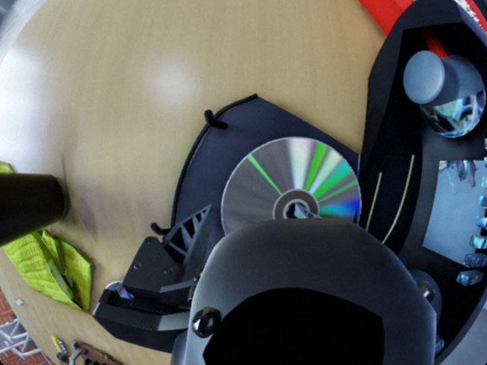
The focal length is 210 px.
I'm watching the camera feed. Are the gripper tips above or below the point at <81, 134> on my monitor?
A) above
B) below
B
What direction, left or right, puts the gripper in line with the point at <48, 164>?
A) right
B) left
B
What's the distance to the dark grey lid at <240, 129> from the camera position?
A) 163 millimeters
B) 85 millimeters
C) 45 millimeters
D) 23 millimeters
A
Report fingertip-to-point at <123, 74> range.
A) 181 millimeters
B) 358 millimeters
A
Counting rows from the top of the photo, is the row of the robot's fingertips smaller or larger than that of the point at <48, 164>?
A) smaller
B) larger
B
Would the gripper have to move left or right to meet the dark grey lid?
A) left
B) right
A
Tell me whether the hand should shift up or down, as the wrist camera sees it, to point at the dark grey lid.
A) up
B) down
A
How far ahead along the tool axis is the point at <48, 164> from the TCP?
28 millimeters
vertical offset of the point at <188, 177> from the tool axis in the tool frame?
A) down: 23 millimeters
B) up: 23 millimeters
B
